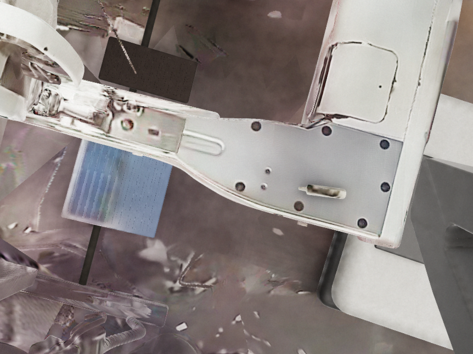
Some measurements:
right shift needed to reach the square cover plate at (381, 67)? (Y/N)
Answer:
Y
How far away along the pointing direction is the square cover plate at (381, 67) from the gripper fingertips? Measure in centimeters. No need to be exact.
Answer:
32 centimeters in the pointing direction.
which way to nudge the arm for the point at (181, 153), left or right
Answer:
Left, judging by the image.
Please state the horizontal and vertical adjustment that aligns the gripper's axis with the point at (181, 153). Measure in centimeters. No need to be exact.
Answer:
In the gripper's own frame, pointing the fingers straight at the point at (181, 153) calls for a shift of 2 centimeters left and 15 centimeters down.
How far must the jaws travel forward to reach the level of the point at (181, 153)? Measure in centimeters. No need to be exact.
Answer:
About 27 centimeters along the axis.
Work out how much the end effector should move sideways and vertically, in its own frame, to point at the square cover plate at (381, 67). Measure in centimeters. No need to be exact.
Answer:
It's 15 centimeters right and 9 centimeters down in the gripper's frame.
